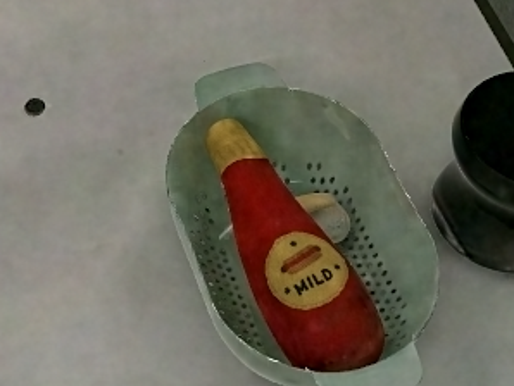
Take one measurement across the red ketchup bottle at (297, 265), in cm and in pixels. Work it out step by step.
Real size ≈ 7.3 cm
Opposite edges: (251, 289), (336, 246)
Size in the image = sqrt((336 - 251)^2 + (289 - 246)^2) = 95 px
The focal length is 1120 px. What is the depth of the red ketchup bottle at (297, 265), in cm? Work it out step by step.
Depth = focal length * real size / size in the image = 1120 * 7.3 / 95 = 86.1 cm
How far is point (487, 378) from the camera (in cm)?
88.0
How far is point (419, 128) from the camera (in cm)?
102.7
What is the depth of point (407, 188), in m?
0.988
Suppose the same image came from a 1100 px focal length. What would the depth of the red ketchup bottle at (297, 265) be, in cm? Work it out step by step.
Depth = focal length * real size / size in the image = 1100 * 7.3 / 95 = 84.5 cm
